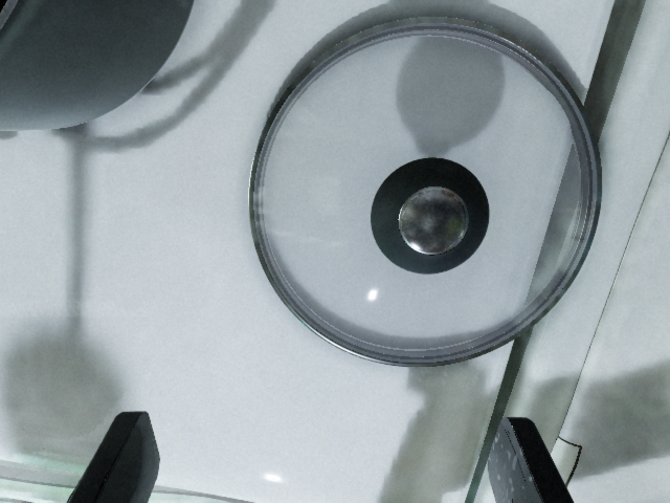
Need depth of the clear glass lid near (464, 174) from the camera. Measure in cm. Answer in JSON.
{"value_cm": 19.1}

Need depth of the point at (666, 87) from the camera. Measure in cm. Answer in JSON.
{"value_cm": 22.6}

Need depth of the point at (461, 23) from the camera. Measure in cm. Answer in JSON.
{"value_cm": 21.6}

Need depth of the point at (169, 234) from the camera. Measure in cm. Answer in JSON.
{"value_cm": 25.7}

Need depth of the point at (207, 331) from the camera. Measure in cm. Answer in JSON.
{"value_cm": 27.1}

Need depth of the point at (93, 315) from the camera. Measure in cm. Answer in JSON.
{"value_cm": 27.1}

